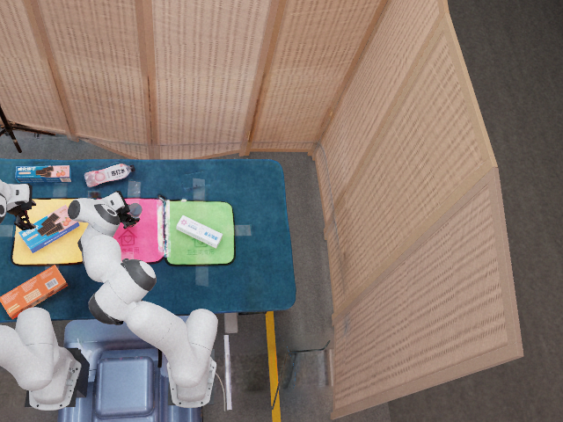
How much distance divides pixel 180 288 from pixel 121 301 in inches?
25.50

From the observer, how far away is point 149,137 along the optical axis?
290.0 cm

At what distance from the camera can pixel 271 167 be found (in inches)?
99.25

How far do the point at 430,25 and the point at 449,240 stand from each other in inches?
28.96

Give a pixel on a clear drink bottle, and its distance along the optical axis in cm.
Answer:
(101,174), 228.8 cm

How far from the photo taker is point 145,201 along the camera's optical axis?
2331mm

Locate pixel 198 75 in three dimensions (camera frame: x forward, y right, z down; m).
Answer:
(2.550, -0.391, -0.639)

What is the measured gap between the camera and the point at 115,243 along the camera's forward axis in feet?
5.50

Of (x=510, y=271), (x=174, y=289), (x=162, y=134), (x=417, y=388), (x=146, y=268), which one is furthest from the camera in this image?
(x=162, y=134)

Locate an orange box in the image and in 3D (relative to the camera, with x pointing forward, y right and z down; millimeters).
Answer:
(21, 301), at (2022, -982, 341)

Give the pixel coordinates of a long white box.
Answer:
[214,237]

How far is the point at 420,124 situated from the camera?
1.95 metres

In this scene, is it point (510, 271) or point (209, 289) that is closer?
point (510, 271)

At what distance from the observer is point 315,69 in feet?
8.83

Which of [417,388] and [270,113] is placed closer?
[417,388]

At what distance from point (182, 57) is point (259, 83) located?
1.602 ft

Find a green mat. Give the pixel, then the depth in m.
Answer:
(220, 214), 2.368 m

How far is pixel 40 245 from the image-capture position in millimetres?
2140

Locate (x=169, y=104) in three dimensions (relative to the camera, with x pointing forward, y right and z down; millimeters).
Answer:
(2679, -555, -529)

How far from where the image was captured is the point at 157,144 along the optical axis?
296.4cm

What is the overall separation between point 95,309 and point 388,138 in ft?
4.36
